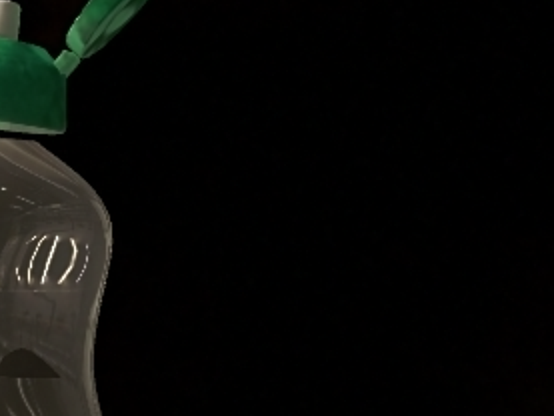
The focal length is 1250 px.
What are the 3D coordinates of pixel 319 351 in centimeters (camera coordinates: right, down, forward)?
(2.8, 9.7, 84.2)

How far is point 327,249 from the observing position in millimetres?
827

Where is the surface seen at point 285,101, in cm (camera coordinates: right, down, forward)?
(0.5, -7.7, 91.0)

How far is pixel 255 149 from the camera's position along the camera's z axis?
910 millimetres

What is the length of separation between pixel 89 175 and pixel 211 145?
0.300 feet

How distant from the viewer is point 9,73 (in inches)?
10.16

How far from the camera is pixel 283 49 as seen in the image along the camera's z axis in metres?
0.810

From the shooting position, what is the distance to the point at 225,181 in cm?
90.3

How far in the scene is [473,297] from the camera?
62.6cm

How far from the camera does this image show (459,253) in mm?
642

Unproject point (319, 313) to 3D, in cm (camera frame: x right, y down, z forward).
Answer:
(2.8, 7.1, 84.2)

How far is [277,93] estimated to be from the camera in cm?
91.5

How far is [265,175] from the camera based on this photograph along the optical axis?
912 mm
